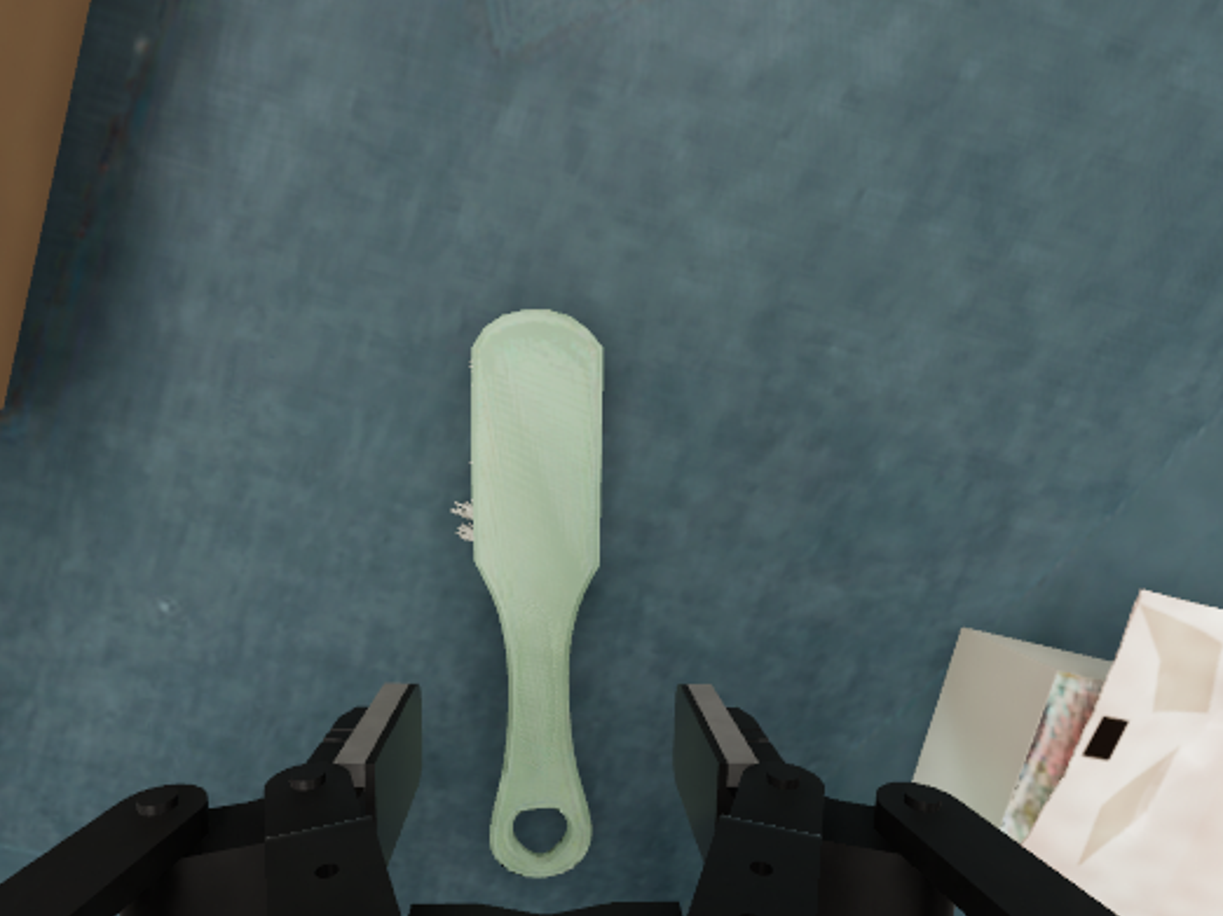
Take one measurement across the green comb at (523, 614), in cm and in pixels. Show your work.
Physical span ≈ 16.4 cm
Edges: (517, 873), (531, 309)
Span in pixels = √((531 - 517)² + (873 - 309)²) = 564 px
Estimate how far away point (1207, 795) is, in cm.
16.9
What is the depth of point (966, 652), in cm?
21.2
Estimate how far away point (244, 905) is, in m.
0.099
